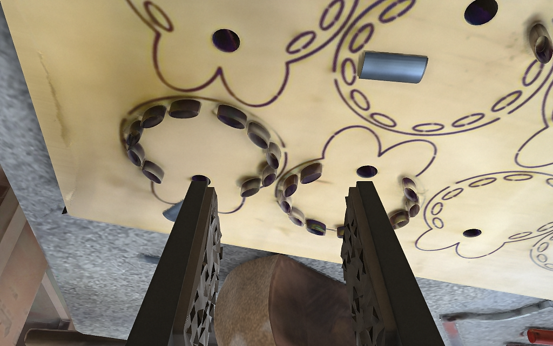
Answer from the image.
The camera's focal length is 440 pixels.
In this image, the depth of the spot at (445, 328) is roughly 0.454 m.
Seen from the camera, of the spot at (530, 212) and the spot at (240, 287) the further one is the spot at (240, 287).
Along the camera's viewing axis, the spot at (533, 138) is 0.196 m out.
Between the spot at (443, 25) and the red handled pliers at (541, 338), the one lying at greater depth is the red handled pliers at (541, 338).
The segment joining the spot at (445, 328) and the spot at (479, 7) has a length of 0.382 m.
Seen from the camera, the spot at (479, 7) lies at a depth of 0.158 m.
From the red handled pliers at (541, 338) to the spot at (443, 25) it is 0.406 m.
